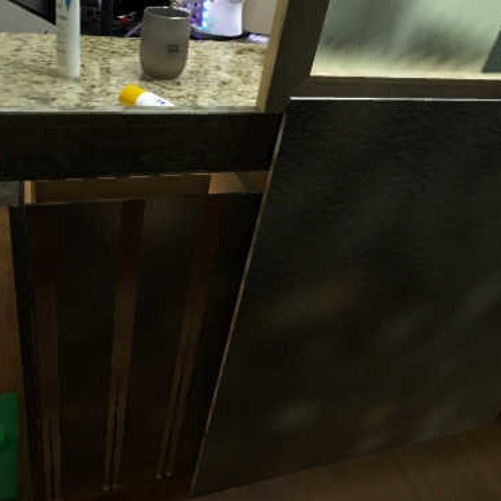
Prompt: Give me the range from the camera to the grey cup at (157,63). Answer in inches. Answer in JSON.
Response: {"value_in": 32.4}

Prompt: How much length does the grey cup at (157,63) have? Answer in inches. Answer in JSON.
Response: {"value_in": 5.2}

Prompt: Can I get the width of the grey cup at (157,63)? Answer in inches. Answer in JSON.
Response: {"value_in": 3.3}

